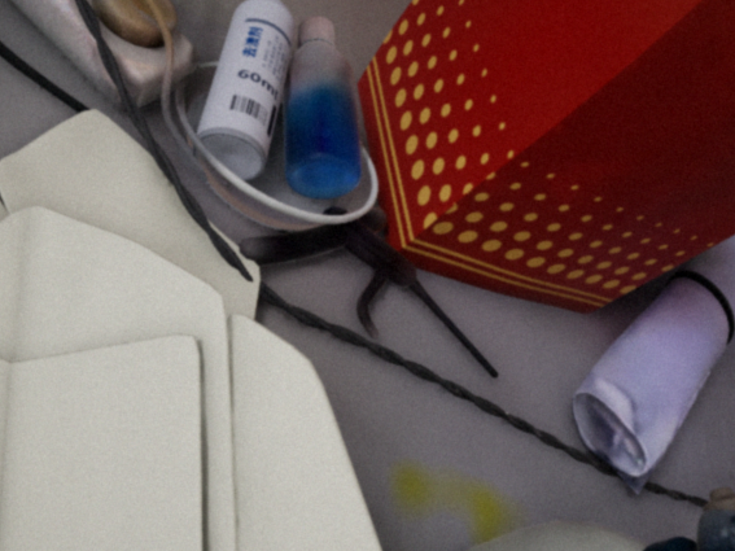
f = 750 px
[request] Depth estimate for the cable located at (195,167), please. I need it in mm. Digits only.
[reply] 406
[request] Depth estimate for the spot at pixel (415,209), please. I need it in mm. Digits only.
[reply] 457
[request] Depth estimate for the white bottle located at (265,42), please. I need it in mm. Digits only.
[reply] 426
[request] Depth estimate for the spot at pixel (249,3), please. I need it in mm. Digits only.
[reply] 444
